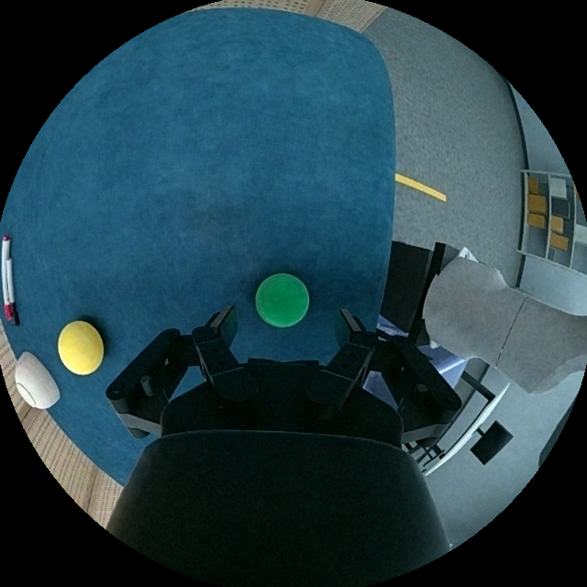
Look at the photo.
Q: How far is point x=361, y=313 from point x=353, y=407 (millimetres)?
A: 214
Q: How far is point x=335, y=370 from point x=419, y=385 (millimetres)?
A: 36
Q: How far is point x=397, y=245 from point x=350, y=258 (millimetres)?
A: 165
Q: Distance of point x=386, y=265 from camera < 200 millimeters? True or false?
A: false
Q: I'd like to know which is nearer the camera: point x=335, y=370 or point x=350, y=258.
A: point x=335, y=370
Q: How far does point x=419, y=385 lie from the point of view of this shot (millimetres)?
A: 66
